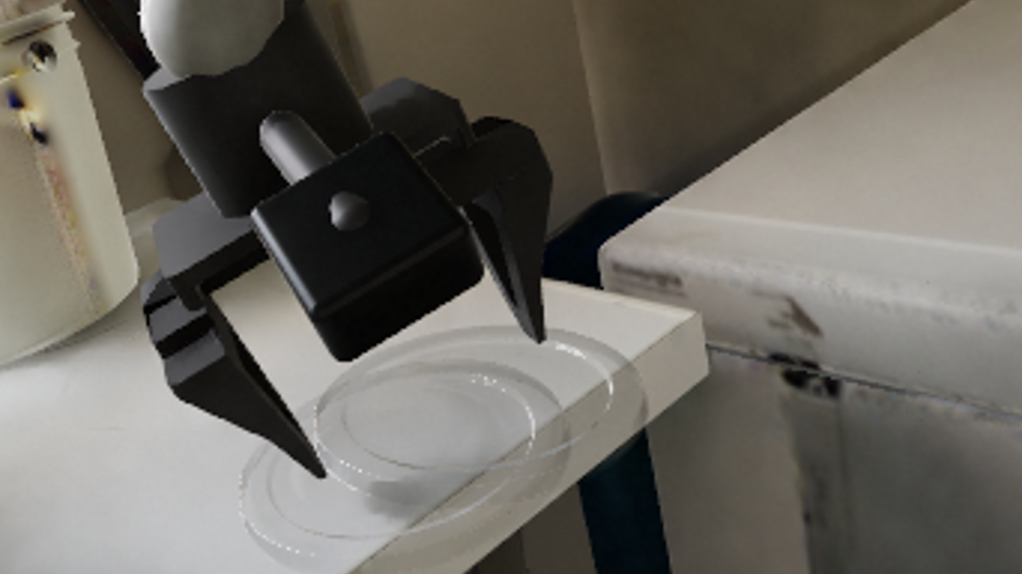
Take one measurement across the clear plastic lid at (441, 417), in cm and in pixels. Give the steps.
True span ≈ 12.2 cm
Edge pixels: (314, 417), (648, 417)
Span in pixels = 648 - 314 = 334 px
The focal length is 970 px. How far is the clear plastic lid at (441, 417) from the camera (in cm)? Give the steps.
Distance = focal length · true span / span in pixels = 970 · 12.2 / 334 = 35.4 cm
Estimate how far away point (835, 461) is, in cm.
44.8
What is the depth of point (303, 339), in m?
0.487
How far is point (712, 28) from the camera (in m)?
1.072
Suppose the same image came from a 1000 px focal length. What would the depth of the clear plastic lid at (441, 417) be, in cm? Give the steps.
Distance = focal length · true span / span in pixels = 1000 · 12.2 / 334 = 36.5 cm
